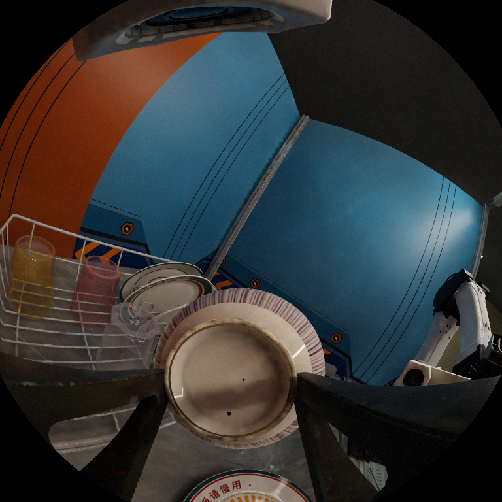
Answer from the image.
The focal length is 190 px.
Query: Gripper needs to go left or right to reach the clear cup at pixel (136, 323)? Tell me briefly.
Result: Left!
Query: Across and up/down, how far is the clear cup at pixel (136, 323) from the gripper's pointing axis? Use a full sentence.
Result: Move the gripper 12.0 centimetres to the left and 1.5 centimetres down.
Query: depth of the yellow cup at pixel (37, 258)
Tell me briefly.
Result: Its depth is about 12.7 centimetres.
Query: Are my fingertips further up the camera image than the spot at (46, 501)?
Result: Yes.
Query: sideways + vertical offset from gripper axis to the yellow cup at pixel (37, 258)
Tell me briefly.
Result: Go 24.7 centimetres to the left and 5.1 centimetres up.
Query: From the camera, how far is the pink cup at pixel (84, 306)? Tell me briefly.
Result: The pink cup at pixel (84, 306) sits about 19.1 centimetres away.
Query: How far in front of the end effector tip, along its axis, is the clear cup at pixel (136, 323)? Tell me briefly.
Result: That'd be 11.9 centimetres.
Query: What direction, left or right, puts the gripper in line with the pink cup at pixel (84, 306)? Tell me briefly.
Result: Going by the photo, left.
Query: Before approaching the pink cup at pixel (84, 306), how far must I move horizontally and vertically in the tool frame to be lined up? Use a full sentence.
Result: It's 22.5 centimetres to the left and 1.1 centimetres down in the gripper's frame.
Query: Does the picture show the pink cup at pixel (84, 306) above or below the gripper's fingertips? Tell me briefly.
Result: The pink cup at pixel (84, 306) appears above the gripper's fingertips in the picture.
